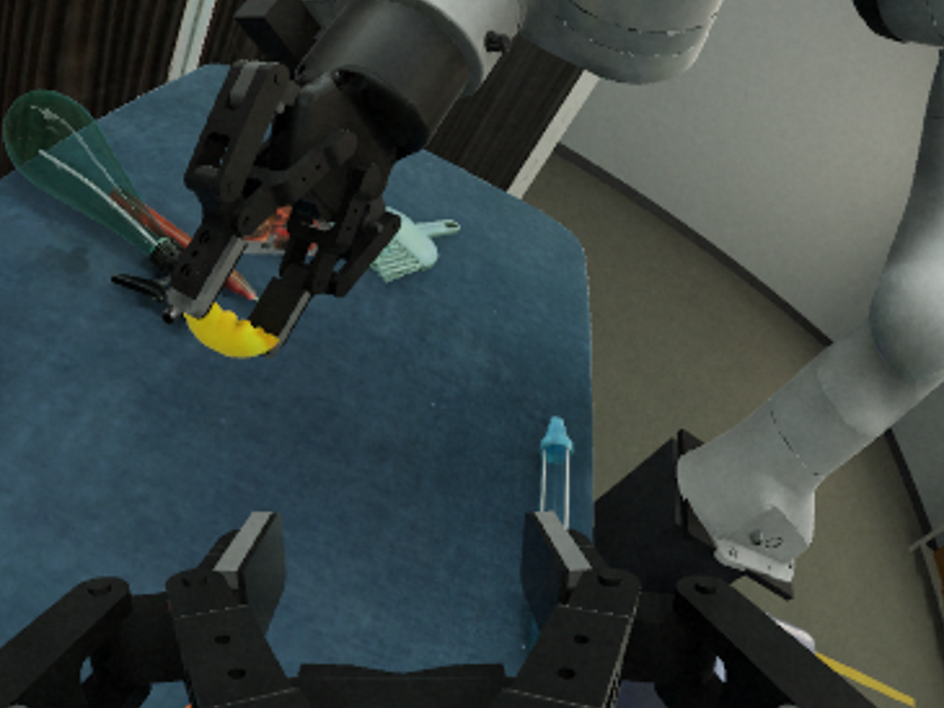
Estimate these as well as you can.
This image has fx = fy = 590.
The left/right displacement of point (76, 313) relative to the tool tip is 27.3 cm left.
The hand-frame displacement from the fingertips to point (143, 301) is 22.7 cm left, 6.6 cm up and 34.8 cm forward.
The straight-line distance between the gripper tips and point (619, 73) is 27.6 cm.
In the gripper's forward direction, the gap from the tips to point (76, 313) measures 30.7 cm.
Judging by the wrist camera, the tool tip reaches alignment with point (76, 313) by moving up.
